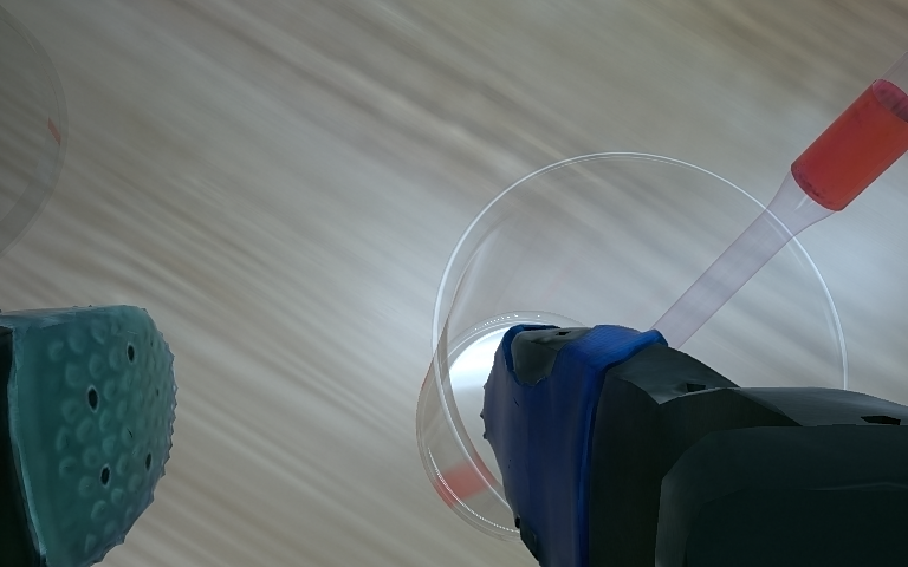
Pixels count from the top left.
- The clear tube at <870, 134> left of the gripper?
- no
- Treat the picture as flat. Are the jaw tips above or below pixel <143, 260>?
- below
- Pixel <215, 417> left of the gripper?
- yes
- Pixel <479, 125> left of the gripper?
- no
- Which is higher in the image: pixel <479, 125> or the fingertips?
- pixel <479, 125>
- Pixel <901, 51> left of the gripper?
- no
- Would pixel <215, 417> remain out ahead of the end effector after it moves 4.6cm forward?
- yes
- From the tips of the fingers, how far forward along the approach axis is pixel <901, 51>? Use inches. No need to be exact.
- 8in
